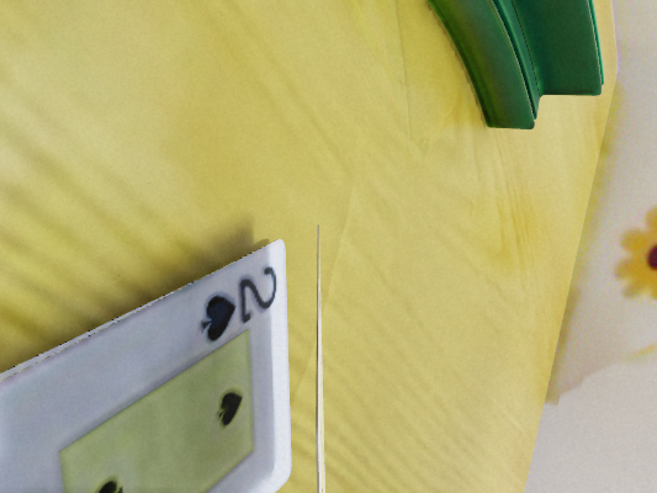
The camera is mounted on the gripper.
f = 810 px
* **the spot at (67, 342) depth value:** 0.13 m
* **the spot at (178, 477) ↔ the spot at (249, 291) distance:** 0.04 m
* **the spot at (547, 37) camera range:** 0.28 m
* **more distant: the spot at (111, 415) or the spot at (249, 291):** The spot at (249, 291)
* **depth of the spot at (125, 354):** 0.14 m
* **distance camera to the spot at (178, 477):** 0.16 m
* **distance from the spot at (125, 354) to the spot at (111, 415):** 0.01 m
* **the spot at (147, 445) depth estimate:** 0.15 m
